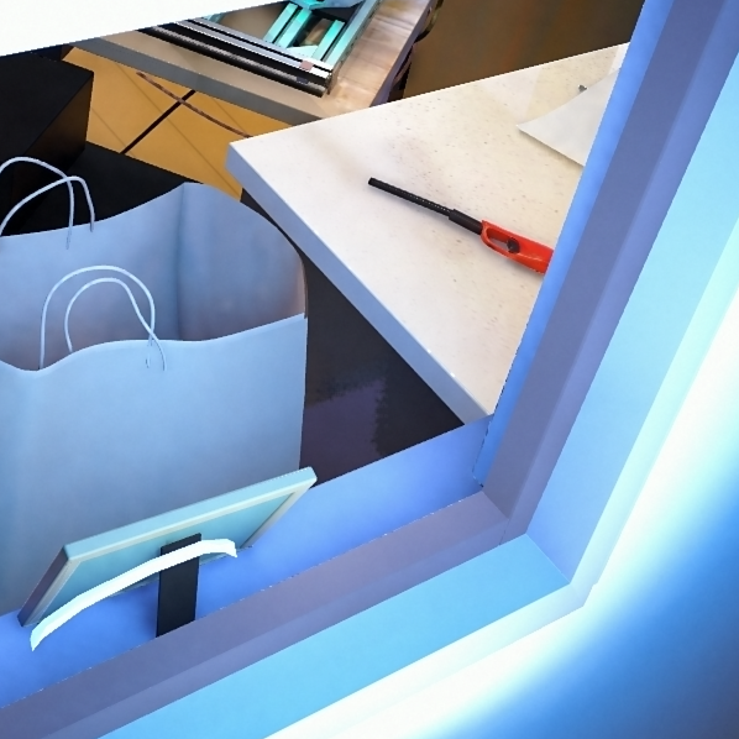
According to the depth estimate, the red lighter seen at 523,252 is 180cm from the camera.
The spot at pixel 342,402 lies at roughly 187cm from the camera.
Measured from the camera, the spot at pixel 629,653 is 144cm away.
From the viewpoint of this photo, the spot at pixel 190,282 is 172cm away.
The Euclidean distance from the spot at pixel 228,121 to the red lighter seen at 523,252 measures 179cm.
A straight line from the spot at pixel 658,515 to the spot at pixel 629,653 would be 24cm long.
